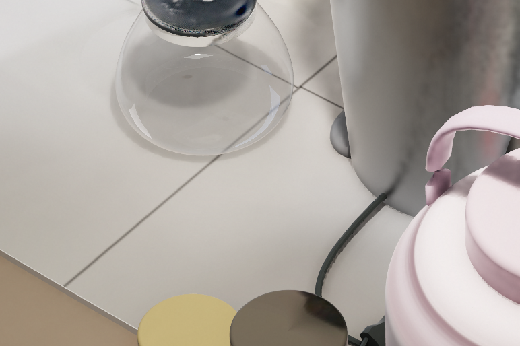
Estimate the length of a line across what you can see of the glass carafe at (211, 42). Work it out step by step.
Real size: about 14.4 cm
Edges: (115, 85), (270, 17)
Size in pixels = sqrt((270 - 115)^2 + (85 - 17)^2) = 169 px
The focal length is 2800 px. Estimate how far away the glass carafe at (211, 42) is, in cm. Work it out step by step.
Depth = focal length * real size / size in pixels = 2800 * 14.4 / 169 = 238.6 cm
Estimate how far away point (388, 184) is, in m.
2.29
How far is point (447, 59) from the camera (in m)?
2.16
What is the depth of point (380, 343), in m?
2.18
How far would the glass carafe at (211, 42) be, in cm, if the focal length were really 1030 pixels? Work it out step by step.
Depth = focal length * real size / size in pixels = 1030 * 14.4 / 169 = 87.8 cm
